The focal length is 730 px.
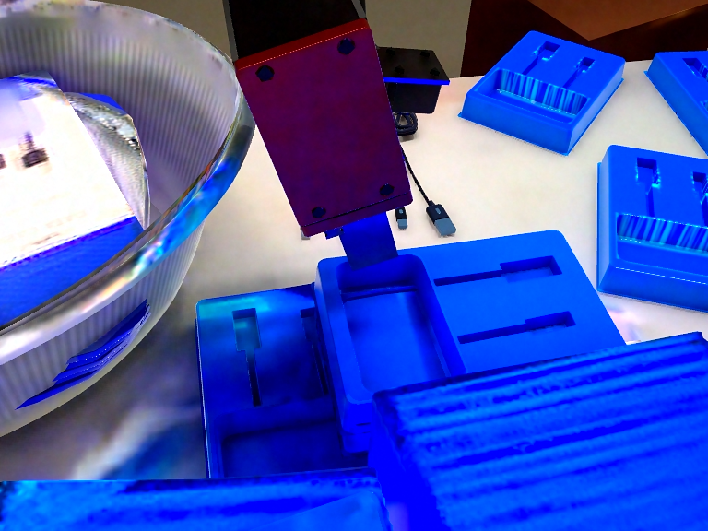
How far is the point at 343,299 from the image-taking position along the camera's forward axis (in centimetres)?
40.3

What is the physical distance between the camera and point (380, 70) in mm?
226

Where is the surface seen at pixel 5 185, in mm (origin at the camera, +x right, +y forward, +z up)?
(-210, 440, 48)

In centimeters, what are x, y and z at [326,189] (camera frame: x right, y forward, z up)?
(-0.9, 25.5, 2.7)

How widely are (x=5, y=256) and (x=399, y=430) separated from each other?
0.244m

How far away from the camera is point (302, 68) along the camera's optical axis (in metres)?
0.220

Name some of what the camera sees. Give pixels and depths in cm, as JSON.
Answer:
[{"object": "black cable", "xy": [441, 217], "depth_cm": 52.4}, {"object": "blue plastic tray", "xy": [542, 96], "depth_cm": 63.9}]

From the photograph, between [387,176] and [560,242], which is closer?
[387,176]

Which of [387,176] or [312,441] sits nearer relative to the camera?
[387,176]

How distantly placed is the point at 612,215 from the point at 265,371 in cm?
26.8

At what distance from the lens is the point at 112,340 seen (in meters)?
0.370

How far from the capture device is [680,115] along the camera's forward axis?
637 mm

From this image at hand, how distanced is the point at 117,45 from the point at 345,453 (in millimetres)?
337

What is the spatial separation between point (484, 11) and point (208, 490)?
122.2 centimetres

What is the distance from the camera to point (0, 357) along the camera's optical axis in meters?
0.300

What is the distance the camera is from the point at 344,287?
0.409 metres

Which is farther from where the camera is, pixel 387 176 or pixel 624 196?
pixel 624 196

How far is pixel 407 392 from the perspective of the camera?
303 mm
